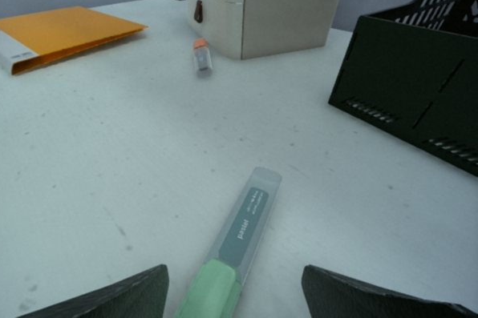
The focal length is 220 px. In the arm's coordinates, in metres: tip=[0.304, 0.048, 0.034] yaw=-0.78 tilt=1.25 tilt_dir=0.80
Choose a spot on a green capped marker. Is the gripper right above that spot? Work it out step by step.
Green capped marker: pixel (228, 242)
Going straight down, the gripper lands at: (232, 276)
Error right in the image ≈ -0.001 m
Error up in the image ≈ 0.018 m
Image right, in the arm's axes = (cos(yaw), sin(yaw)) = (cos(-0.78), sin(-0.78)) = (0.711, -0.703)
Image up, in the arm's axes = (-sin(yaw), cos(yaw)) = (0.703, 0.711)
Move = error right × image right + error up × image up = -0.001 × (0.711, -0.703) + 0.018 × (0.703, 0.711) = (0.012, 0.014) m
Goal = tip + move = (0.304, 0.048) + (0.012, 0.014) = (0.316, 0.062) m
Length of the move = √(0.012² + 0.014²) = 0.018 m
Lined up (within 0.02 m)? 0.018 < 0.02, so yes
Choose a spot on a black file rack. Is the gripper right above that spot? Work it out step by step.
Black file rack: pixel (419, 82)
Going straight down, the gripper lands at: (232, 276)
Error right in the image ≈ 0.157 m
Error up in the image ≈ 0.137 m
Image right, in the arm's axes = (cos(yaw), sin(yaw)) = (cos(-0.78), sin(-0.78)) = (0.711, -0.703)
Image up, in the arm's axes = (-sin(yaw), cos(yaw)) = (0.703, 0.711)
Move = error right × image right + error up × image up = 0.157 × (0.711, -0.703) + 0.137 × (0.703, 0.711) = (0.208, -0.013) m
Goal = tip + move = (0.304, 0.048) + (0.208, -0.013) = (0.512, 0.035) m
Length of the move = √(0.208² + (-0.013)²) = 0.208 m
Lined up (within 0.02 m)? 0.208 ≥ 0.02, so no
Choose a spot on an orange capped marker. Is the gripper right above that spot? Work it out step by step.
Orange capped marker: pixel (204, 62)
Going straight down, the gripper lands at: (232, 276)
Error right in the image ≈ -0.030 m
Error up in the image ≈ 0.276 m
Image right, in the arm's axes = (cos(yaw), sin(yaw)) = (cos(-0.78), sin(-0.78)) = (0.711, -0.703)
Image up, in the arm's axes = (-sin(yaw), cos(yaw)) = (0.703, 0.711)
Move = error right × image right + error up × image up = -0.030 × (0.711, -0.703) + 0.276 × (0.703, 0.711) = (0.173, 0.217) m
Goal = tip + move = (0.304, 0.048) + (0.173, 0.217) = (0.477, 0.265) m
Length of the move = √(0.173² + 0.217²) = 0.278 m
Lined up (within 0.02 m)? 0.278 ≥ 0.02, so no
